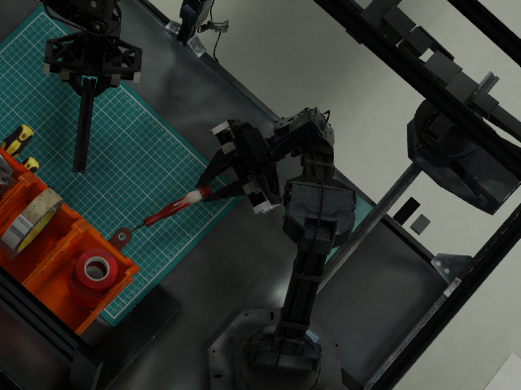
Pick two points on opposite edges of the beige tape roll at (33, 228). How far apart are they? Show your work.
Real size ~ 11.8 cm
Edges: (2, 253), (58, 194)
Size in pixels = sqrt((58 - 2)**2 + (253 - 194)**2) = 81 px
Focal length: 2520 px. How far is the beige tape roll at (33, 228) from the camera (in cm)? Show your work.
Distance from the camera = focal length * real size / size in pixels = 2520 * 11.8 / 81 = 367.1 cm
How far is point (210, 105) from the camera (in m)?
4.045
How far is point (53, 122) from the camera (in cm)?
401.1
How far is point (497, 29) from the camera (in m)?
3.044
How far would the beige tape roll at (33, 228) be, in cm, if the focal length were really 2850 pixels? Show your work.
Distance from the camera = focal length * real size / size in pixels = 2850 * 11.8 / 81 = 415.2 cm
